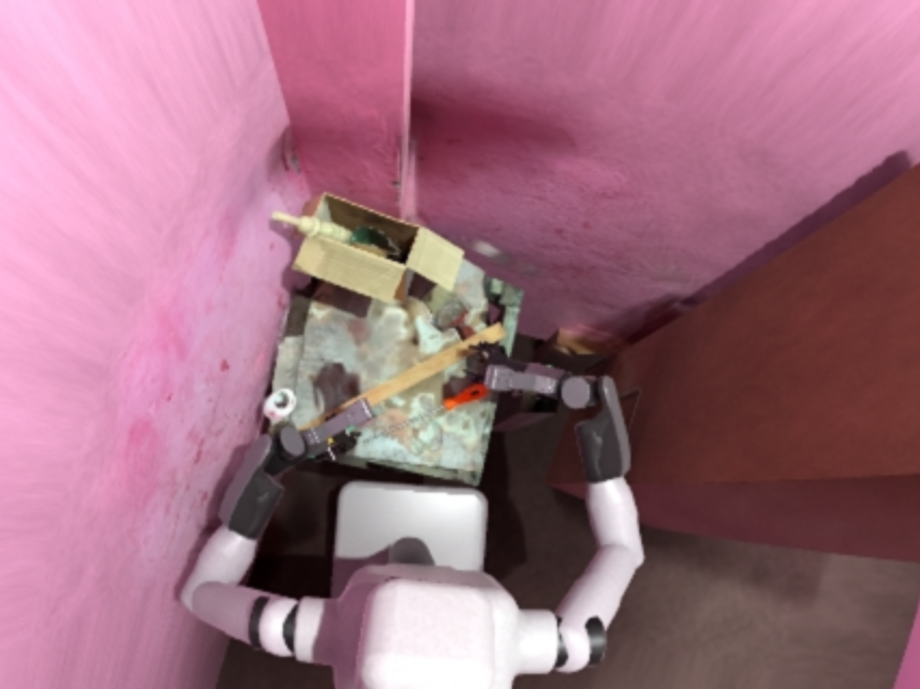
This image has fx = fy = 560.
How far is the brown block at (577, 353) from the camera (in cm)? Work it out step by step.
Physical size ≈ 21.1 cm
Opposite edges: (542, 343), (601, 360)
Size in pixels = sqrt((601 - 542)^2 + (360 - 343)^2) = 61 px
Distance = focal length * physical size / size in pixels = 560 * 21.1 / 61 = 193.7 cm
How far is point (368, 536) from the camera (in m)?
1.702
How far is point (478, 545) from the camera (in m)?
1.696
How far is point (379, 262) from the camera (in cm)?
109.8
